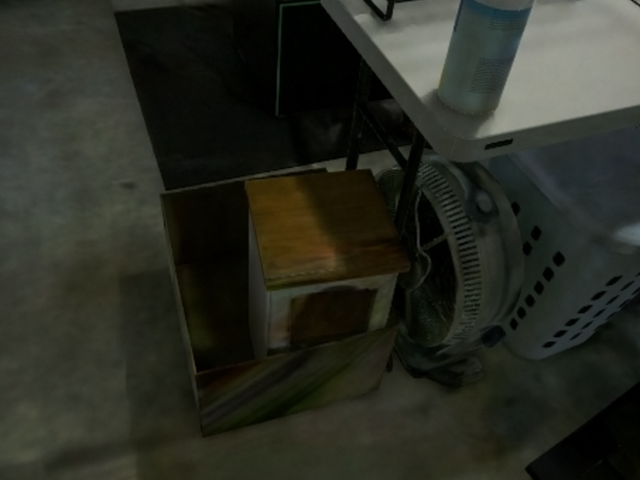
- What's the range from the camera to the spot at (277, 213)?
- The depth is 1.25 meters.
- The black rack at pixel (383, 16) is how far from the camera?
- I'd estimate 1.19 meters.
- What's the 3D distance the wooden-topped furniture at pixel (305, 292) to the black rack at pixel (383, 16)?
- About 0.58 meters.
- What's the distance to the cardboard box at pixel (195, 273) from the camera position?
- The camera is 1.80 meters from the cardboard box at pixel (195, 273).
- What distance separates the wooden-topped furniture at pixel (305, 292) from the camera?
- About 1.19 meters.
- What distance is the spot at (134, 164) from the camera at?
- Close to 2.10 meters.
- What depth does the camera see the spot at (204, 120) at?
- It's about 2.27 meters away.
